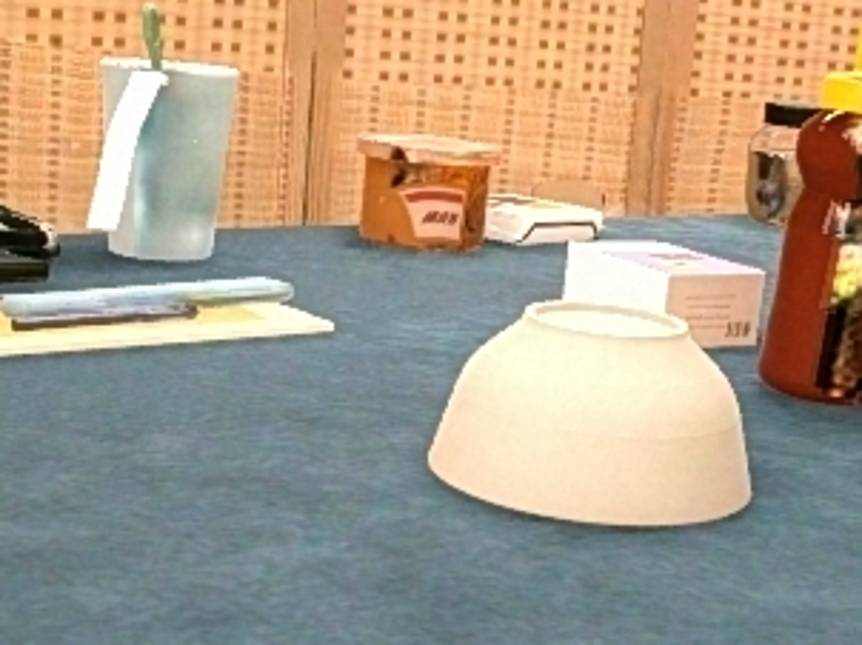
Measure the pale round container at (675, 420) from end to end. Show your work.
True span ~ 9.9 cm
Edges: (442, 413), (738, 413)
Span in the image = 738 - 442 = 296 px
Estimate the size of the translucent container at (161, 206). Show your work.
True span ~ 10.8 cm
Edges: (154, 259), (169, 63)
Span in the image = sqrt((169 - 154)**2 + (259 - 63)**2) = 197 px
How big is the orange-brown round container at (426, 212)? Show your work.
True span ~ 7.8 cm
Edges: (363, 199), (484, 211)
Span in the image = sqrt((484 - 363)**2 + (211 - 199)**2) = 122 px
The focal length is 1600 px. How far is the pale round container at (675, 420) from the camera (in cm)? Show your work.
Depth = focal length * true span / span in the image = 1600 * 9.9 / 296 = 53.5 cm
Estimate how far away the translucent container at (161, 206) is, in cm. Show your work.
Depth = focal length * true span / span in the image = 1600 * 10.8 / 197 = 87.7 cm
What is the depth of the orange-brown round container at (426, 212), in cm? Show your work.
Depth = focal length * true span / span in the image = 1600 * 7.8 / 122 = 102.3 cm
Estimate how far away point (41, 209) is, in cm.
123.0
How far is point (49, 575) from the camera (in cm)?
43.0
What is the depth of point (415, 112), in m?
1.496
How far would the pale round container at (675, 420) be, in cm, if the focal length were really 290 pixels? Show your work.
Depth = focal length * true span / span in the image = 290 * 9.9 / 296 = 9.7 cm
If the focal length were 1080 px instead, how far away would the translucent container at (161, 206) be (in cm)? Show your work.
Depth = focal length * true span / span in the image = 1080 * 10.8 / 197 = 59.2 cm
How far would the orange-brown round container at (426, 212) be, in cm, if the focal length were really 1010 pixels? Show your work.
Depth = focal length * true span / span in the image = 1010 * 7.8 / 122 = 64.6 cm
